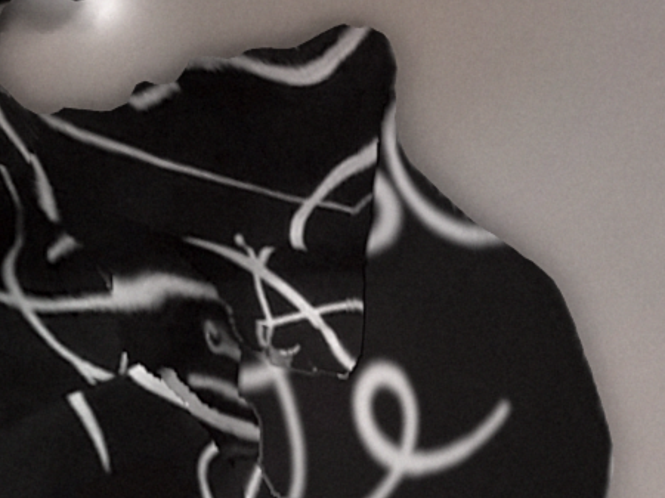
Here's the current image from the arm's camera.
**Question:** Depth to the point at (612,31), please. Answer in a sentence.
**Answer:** From the look of it, the point at (612,31) is 35.2 centimetres from the camera.

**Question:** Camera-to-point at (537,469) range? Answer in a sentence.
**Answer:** In camera coordinates, the point at (537,469) has a depth of 34.2 centimetres.

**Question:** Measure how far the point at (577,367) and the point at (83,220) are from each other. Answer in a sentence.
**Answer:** The Euclidean distance from the point at (577,367) to the point at (83,220) measures 12.7 centimetres.

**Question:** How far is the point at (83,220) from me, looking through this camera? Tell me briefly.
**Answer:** The point at (83,220) is at a depth of 32.1 centimetres.

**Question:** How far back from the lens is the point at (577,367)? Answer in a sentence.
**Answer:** From the lens, the point at (577,367) is about 34.6 centimetres away.

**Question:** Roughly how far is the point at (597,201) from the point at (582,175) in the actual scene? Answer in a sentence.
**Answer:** Going straight from the point at (597,201) to the point at (582,175) covers 0.8 centimetres.

